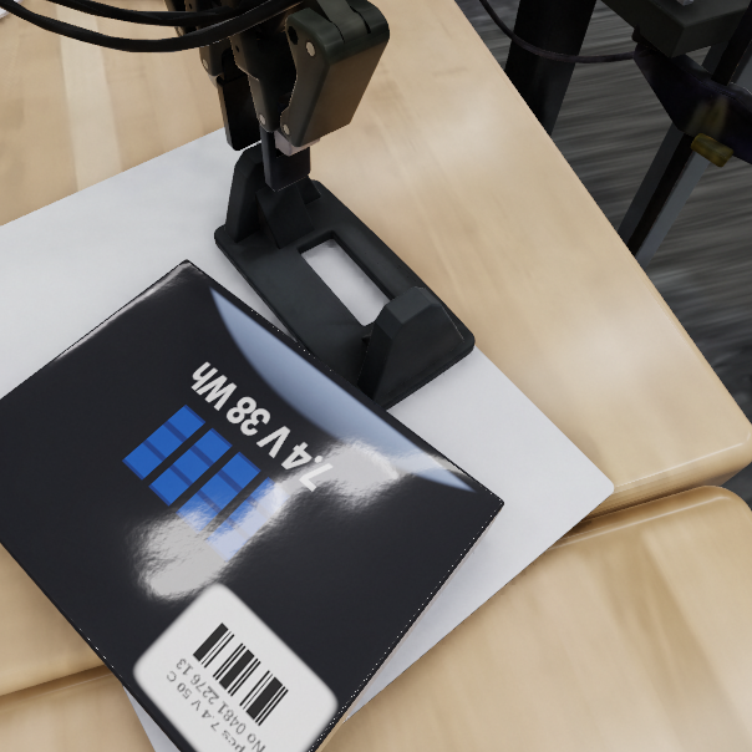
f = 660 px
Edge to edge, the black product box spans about 0.17 meters.
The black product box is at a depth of 0.22 meters.
